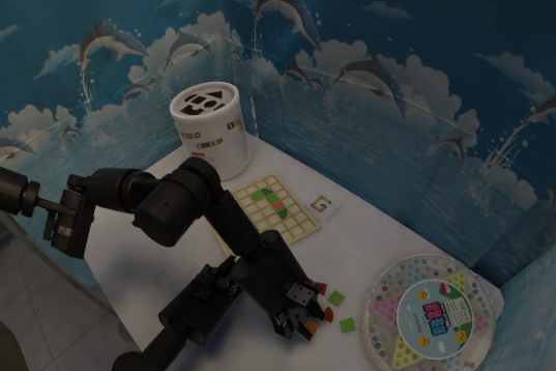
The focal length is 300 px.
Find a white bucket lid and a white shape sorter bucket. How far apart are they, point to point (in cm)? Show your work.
White bucket lid: at (232, 91), depth: about 74.4 cm
White shape sorter bucket: at (220, 139), depth: about 72.3 cm
Offset in the image plane: about 13.4 cm
Depth offset = 74.4 - 72.3 = 2.1 cm
Straight-line distance = sqrt(offset in the image plane^2 + depth offset^2) = sqrt(13.4^2 + 2.1^2) = 13.6 cm
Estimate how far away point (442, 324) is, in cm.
47.5
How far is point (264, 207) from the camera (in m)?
0.747
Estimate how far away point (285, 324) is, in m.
0.458
